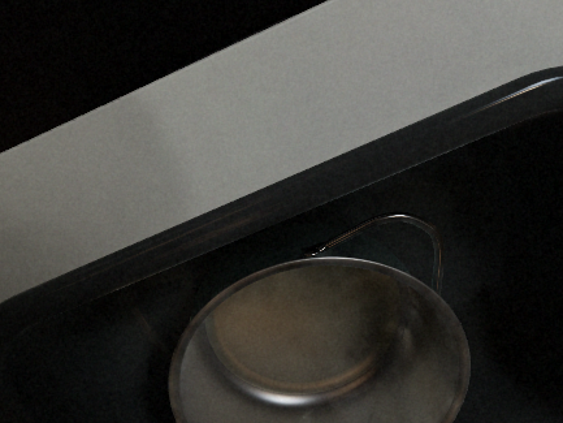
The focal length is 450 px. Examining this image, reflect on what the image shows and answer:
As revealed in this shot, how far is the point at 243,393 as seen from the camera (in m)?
0.236

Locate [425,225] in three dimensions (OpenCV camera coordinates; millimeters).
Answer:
(52, 5, 170)

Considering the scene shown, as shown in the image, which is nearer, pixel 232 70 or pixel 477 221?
pixel 232 70

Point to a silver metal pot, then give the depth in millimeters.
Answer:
(276, 361), 237 millimeters

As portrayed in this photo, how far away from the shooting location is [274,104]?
0.130 metres

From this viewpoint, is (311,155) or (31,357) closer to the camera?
(311,155)

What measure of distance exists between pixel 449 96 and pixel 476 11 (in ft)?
0.073

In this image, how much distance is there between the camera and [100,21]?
613 mm

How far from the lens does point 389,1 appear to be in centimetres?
12.3

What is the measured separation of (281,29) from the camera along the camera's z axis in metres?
0.123

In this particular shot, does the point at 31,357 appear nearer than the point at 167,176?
No

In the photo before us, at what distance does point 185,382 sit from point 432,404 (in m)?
0.109

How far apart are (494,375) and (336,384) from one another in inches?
3.20

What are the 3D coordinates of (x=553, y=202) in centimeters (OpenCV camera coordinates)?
(10.6, -0.3, 18.7)

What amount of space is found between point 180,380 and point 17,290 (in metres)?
0.071

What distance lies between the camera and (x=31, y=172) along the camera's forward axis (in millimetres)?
130

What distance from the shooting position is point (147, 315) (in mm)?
222

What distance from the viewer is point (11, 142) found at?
0.657m
